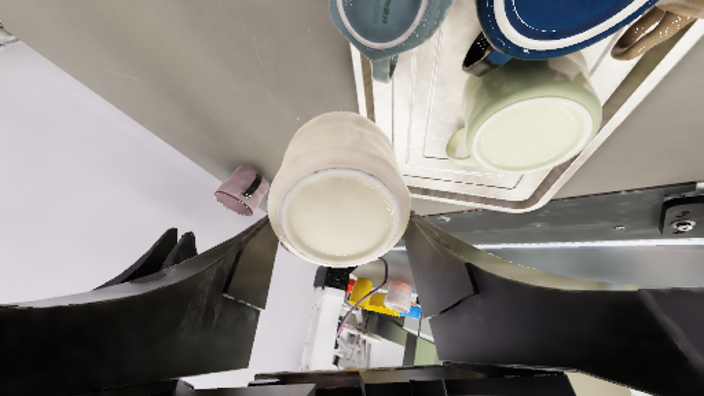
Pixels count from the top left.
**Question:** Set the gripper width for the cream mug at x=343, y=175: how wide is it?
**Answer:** 7.5 centimetres.

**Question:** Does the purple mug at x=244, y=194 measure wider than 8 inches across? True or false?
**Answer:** False.

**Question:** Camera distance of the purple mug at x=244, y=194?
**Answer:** 43.6 centimetres.

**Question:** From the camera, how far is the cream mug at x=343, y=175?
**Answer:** 10.6 centimetres.

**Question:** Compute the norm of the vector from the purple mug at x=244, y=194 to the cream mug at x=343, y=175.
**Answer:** 39.3 centimetres.

